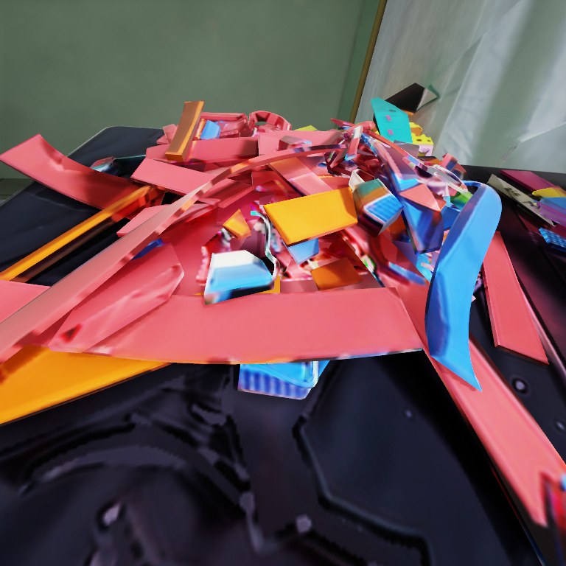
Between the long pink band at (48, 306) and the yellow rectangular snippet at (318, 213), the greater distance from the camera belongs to the yellow rectangular snippet.
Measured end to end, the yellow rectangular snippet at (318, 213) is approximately 43 mm.
